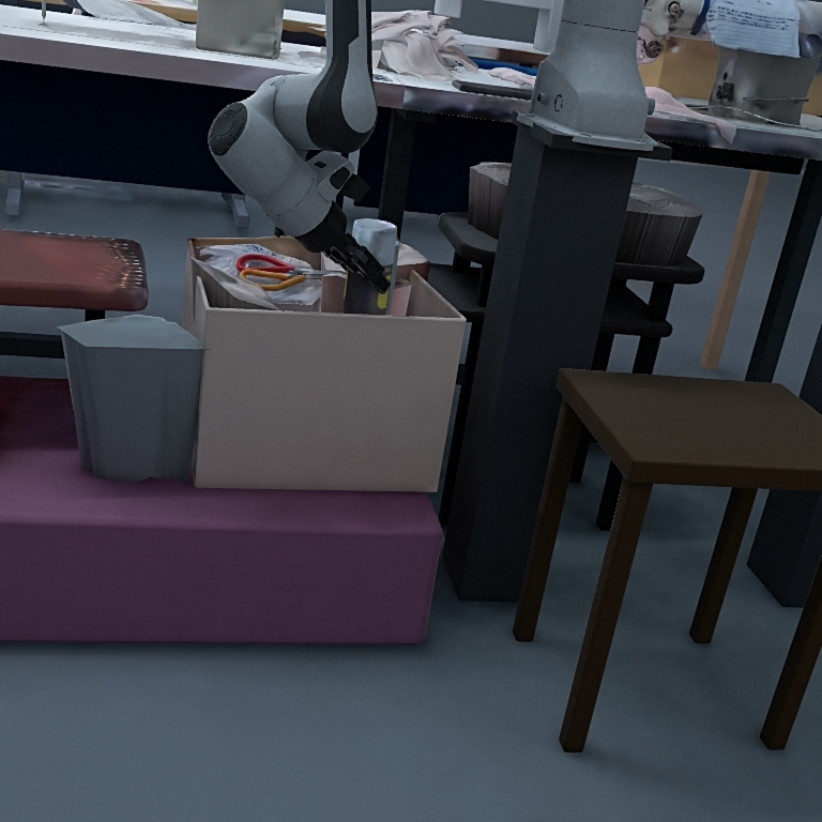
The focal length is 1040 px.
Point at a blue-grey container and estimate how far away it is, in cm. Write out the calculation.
Position in the image: (124, 417)
Opposite edges: (130, 314), (154, 478)
Span in the image = √((154 − 130)² + (478 − 314)²) = 166 px
Actual span ≈ 24.1 cm
Distance from the camera = focal length × actual span / span in the image = 1040 × 24.1 / 166 = 151.0 cm
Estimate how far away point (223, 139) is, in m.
1.298
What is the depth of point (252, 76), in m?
1.745
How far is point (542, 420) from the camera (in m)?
1.619
